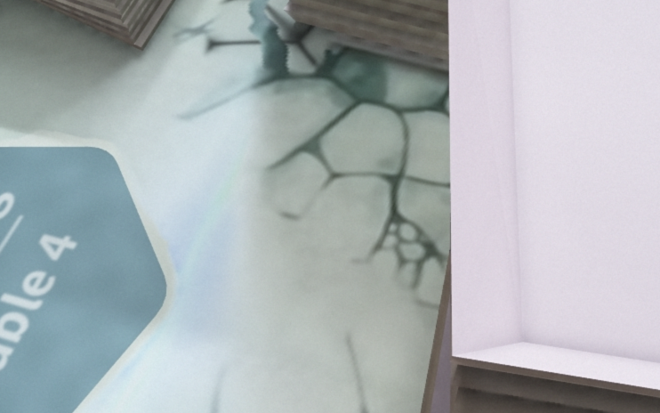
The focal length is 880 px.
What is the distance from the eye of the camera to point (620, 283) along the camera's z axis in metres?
0.102

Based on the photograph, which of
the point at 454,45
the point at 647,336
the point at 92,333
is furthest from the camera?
the point at 92,333

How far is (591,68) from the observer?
12.2 cm

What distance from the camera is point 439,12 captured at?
254mm

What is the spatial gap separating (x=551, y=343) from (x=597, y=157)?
0.028 meters

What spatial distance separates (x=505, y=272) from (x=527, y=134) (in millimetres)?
23

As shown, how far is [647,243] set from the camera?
105 mm

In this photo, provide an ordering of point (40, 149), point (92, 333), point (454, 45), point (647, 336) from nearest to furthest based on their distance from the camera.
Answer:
point (647, 336) < point (454, 45) < point (92, 333) < point (40, 149)

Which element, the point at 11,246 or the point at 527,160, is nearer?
the point at 527,160

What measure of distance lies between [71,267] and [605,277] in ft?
0.569

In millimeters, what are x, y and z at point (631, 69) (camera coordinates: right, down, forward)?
(42, -19, 121)

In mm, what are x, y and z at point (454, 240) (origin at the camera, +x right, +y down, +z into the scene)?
(14, 4, 99)

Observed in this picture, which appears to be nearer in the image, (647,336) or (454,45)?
(647,336)

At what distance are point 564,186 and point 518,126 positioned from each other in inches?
0.45

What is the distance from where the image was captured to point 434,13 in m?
0.255

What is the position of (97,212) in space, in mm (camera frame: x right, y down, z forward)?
(-66, 2, 252)

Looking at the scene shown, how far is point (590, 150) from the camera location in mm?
114

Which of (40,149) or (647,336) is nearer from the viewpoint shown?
(647,336)

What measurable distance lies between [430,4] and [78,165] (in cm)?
11.3

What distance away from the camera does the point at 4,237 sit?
251mm

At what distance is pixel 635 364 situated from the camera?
0.094 meters

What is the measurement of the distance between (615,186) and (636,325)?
0.020 m

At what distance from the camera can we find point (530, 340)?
0.326 feet
